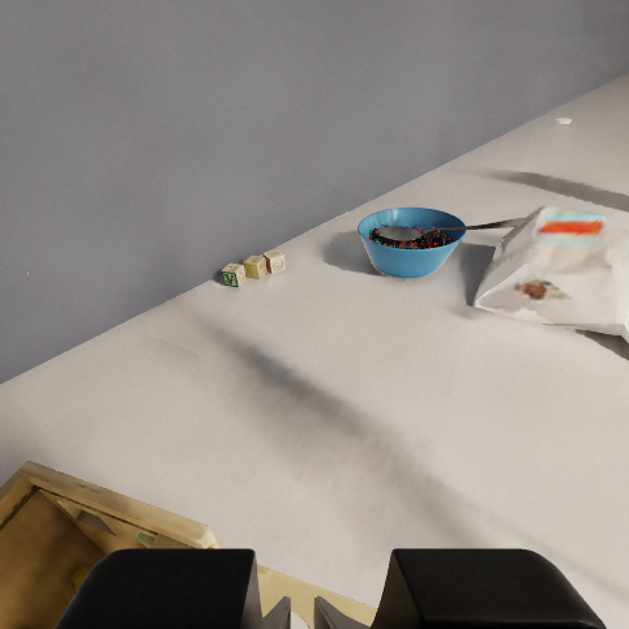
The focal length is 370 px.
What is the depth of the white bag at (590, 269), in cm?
53.1
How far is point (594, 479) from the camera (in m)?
0.350
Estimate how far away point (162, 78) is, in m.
0.491
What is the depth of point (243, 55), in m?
0.549
